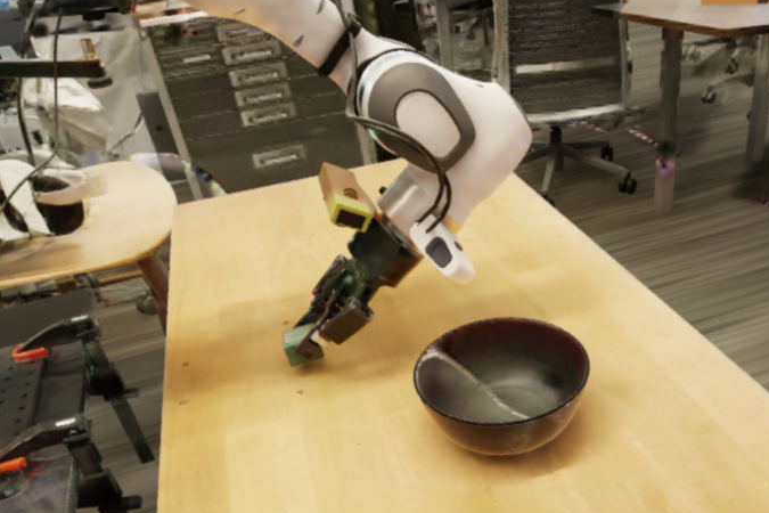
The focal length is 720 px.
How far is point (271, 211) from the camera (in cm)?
123.7
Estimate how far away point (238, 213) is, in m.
1.243
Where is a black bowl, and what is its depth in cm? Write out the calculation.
Location: (513, 391)
Opposite edges: (414, 385), (585, 385)
Apparent span = 585 − 414 = 171 px
True span ≈ 16.5 cm
Depth = focal length × true span ÷ apparent span = 720 × 16.5 ÷ 171 = 69.5 cm
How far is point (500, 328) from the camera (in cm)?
76.1
